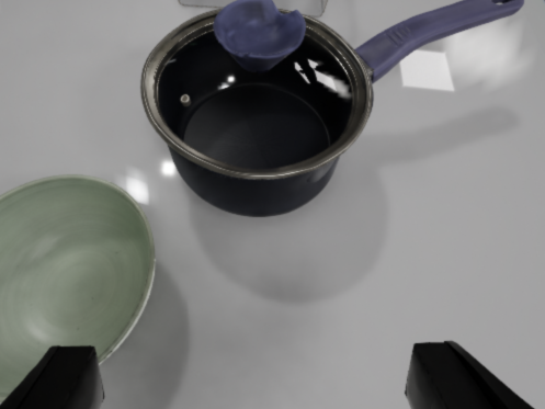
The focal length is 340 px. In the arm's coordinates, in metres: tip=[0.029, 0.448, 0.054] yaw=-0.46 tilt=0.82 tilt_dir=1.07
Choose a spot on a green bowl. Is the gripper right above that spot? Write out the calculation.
Green bowl: at (70, 292)
Where the gripper would land: (251, 367)
Offset right in the image ≈ -0.133 m
Offset up in the image ≈ 0.047 m
Image right, in the arm's axes = (cos(yaw), sin(yaw)) = (cos(-0.46), sin(-0.46)) = (0.896, -0.444)
Image up, in the arm's axes = (-sin(yaw), cos(yaw)) = (0.444, 0.896)
Move = offset right × image right + offset up × image up = -0.133 × (0.896, -0.444) + 0.047 × (0.444, 0.896) = (-0.098, 0.101) m
New position = tip + move = (0.029, 0.448) + (-0.098, 0.101) = (-0.069, 0.549) m
Length of the move = √((-0.098)² + 0.101²) = 0.141 m
Lined up (within 0.02 m)? 0.141 ≥ 0.02, so no
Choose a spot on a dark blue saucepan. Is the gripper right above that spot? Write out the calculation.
Dark blue saucepan: at (426, 30)
Where the gripper would land: (251, 367)
Offset right in the image ≈ 0.135 m
Offset up in the image ≈ 0.233 m
Image right, in the arm's axes = (cos(yaw), sin(yaw)) = (cos(-0.46), sin(-0.46)) = (0.896, -0.444)
Image up, in the arm's axes = (-sin(yaw), cos(yaw)) = (0.444, 0.896)
Move = offset right × image right + offset up × image up = 0.135 × (0.896, -0.444) + 0.233 × (0.444, 0.896) = (0.224, 0.149) m
New position = tip + move = (0.029, 0.448) + (0.224, 0.149) = (0.253, 0.597) m
Length of the move = √(0.224² + 0.149²) = 0.269 m
Lined up (within 0.02 m)? 0.269 ≥ 0.02, so no
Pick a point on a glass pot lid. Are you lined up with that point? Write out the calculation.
Glass pot lid: at (218, 65)
Where the gripper would land: (251, 367)
Offset right in the image ≈ -0.026 m
Offset up in the image ≈ 0.177 m
Image right, in the arm's axes = (cos(yaw), sin(yaw)) = (cos(-0.46), sin(-0.46)) = (0.896, -0.444)
Image up, in the arm's axes = (-sin(yaw), cos(yaw)) = (0.444, 0.896)
Move = offset right × image right + offset up × image up = -0.026 × (0.896, -0.444) + 0.177 × (0.444, 0.896) = (0.055, 0.170) m
New position = tip + move = (0.029, 0.448) + (0.055, 0.170) = (0.084, 0.618) m
Length of the move = √(0.055² + 0.170²) = 0.179 m
Lined up (within 0.02 m)? 0.179 ≥ 0.02, so no
